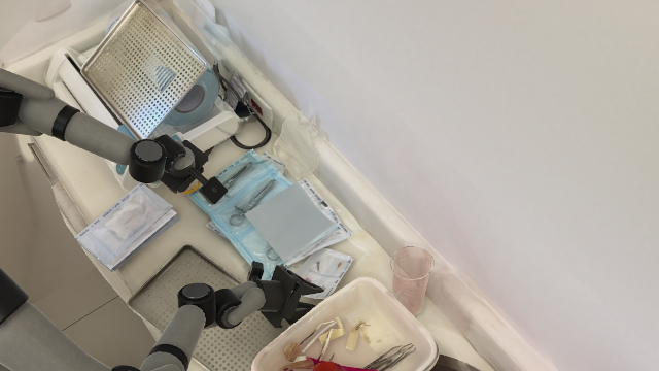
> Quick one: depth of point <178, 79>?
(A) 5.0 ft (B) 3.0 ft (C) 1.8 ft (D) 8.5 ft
A
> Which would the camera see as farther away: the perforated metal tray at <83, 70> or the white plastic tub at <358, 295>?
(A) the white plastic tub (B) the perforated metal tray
B
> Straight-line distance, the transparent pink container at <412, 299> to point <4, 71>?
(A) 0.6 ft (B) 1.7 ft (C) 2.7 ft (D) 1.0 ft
C
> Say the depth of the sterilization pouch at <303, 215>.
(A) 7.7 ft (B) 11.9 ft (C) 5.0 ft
C
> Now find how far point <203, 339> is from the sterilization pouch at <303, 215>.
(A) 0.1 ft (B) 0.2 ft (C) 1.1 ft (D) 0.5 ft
C
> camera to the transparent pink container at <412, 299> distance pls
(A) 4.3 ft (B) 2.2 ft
A
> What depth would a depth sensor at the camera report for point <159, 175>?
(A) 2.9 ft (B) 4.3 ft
B
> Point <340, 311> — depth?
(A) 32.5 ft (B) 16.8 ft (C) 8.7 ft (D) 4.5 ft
D
